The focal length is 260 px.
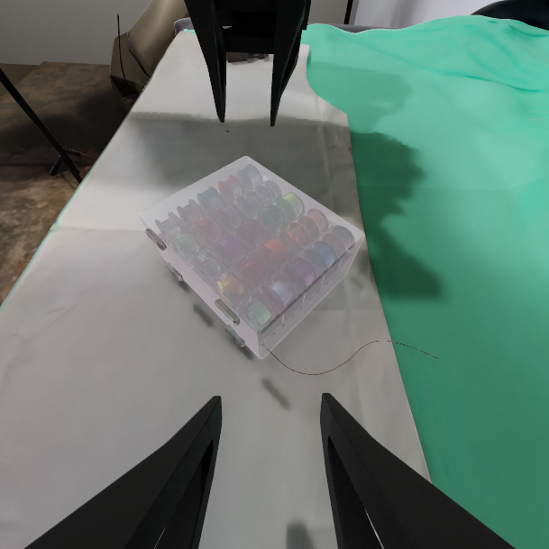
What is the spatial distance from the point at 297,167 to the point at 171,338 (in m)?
0.22

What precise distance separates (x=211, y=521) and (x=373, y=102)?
1.606 ft

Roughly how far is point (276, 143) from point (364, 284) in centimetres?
20.7

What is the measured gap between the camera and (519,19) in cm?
40.6

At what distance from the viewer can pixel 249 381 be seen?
166 mm

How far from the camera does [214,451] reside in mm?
92

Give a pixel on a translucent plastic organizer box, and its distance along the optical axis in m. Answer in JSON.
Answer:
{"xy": [278, 231], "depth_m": 0.167}

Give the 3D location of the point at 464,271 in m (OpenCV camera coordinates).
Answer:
(0.165, -0.002, 0.219)

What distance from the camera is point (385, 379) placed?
16.8 cm

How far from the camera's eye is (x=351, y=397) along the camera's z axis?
0.16 meters

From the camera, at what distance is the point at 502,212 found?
0.26m

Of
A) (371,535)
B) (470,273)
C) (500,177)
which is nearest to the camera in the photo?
(371,535)

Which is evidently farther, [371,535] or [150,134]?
[150,134]

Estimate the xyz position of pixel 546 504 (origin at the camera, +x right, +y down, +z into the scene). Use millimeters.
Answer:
(149, 125, 138)

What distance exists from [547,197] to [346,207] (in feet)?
0.66

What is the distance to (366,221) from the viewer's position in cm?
24.8

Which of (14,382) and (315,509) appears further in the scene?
(14,382)

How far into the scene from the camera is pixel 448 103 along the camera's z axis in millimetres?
384
